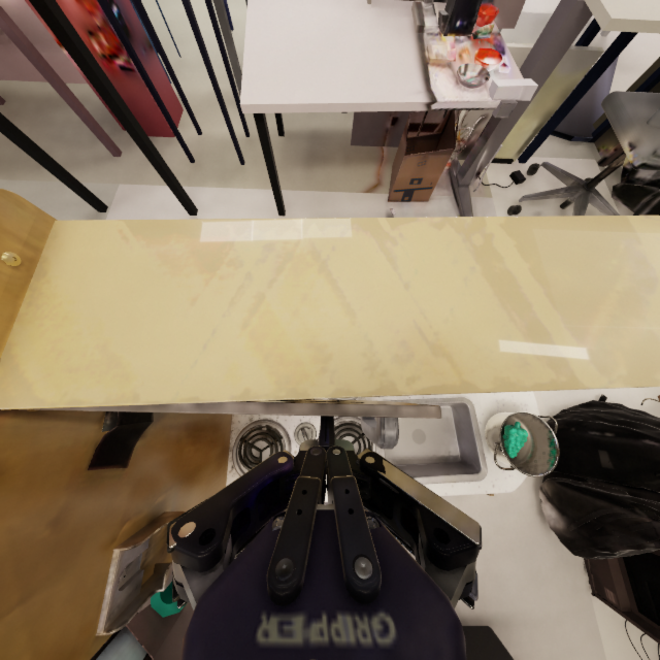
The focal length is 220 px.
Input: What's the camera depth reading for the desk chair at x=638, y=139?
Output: I'd say 99.6 centimetres.
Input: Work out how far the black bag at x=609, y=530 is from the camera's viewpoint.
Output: 73.5 centimetres or so.
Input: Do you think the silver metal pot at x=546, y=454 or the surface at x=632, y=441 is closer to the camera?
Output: I'd say the silver metal pot at x=546, y=454.
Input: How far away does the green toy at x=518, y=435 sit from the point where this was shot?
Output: 50.6 centimetres or so.
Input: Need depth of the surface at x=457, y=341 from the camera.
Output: Roughly 16.5 centimetres from the viewpoint.
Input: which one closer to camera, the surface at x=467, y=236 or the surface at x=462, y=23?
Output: The surface at x=467, y=236 is the nearer one.
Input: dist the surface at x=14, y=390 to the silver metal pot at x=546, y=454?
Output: Roughly 81.6 centimetres.
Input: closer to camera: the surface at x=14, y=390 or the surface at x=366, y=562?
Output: Looks like the surface at x=366, y=562.
